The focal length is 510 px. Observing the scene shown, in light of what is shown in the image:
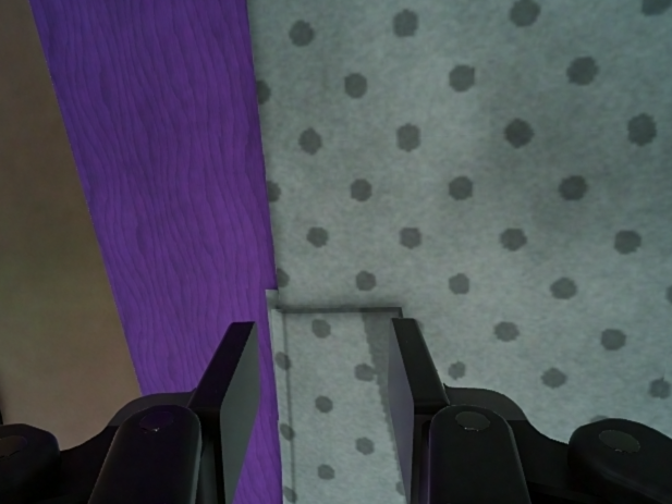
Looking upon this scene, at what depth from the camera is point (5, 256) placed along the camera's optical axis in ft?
1.15

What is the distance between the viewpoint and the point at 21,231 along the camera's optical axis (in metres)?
0.34

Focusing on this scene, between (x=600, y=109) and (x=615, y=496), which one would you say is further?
(x=600, y=109)

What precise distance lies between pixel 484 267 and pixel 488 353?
35 mm

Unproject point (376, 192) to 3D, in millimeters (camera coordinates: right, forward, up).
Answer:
(15, 185, 22)

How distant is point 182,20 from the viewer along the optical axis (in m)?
0.19

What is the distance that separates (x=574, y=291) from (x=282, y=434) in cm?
13.8

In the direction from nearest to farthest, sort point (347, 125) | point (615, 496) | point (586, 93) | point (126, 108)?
1. point (615, 496)
2. point (586, 93)
3. point (347, 125)
4. point (126, 108)

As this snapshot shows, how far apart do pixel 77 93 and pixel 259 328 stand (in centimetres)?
12.4

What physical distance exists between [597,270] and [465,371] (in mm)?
61

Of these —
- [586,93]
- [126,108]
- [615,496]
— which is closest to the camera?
[615,496]

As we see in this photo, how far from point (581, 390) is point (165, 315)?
0.584ft

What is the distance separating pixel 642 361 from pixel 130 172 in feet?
0.70

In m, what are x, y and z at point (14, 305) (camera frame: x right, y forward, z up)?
(-0.230, 0.364, -0.038)

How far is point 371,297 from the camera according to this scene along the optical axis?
199 mm

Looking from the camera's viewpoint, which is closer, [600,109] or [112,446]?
[112,446]

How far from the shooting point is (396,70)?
170 mm

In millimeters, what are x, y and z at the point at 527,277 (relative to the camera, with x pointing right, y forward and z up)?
(68, 181, -9)

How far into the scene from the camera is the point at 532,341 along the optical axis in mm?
188

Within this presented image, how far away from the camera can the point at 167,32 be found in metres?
0.19

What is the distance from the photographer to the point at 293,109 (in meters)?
0.18

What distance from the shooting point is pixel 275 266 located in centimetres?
21.1
